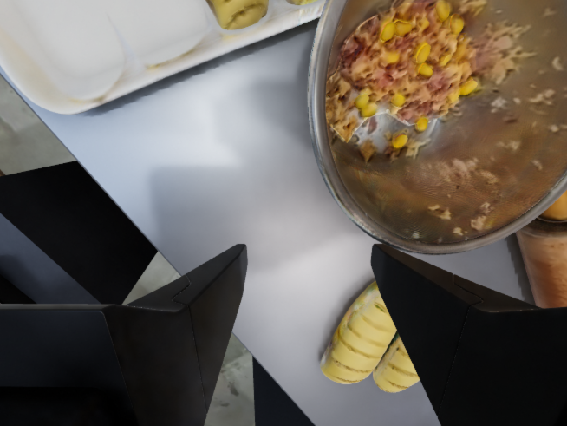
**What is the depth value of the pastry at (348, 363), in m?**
Roughly 0.236 m from the viewpoint.

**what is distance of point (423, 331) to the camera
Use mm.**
I'd estimate 73 mm.

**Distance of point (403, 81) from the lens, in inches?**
Roughly 7.0 in.

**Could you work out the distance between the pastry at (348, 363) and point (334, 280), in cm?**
7.6 cm

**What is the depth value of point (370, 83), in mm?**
178 mm or so.

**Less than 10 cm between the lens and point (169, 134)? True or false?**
False

